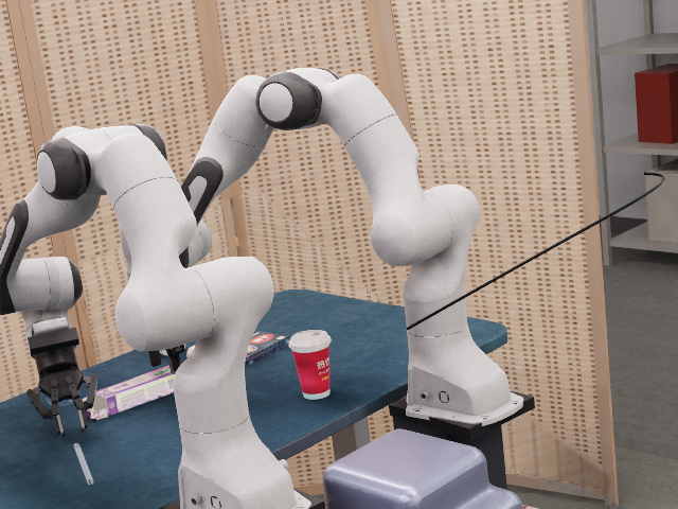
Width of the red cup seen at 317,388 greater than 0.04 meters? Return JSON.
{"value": true}
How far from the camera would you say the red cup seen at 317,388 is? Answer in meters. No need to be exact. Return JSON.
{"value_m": 2.4}
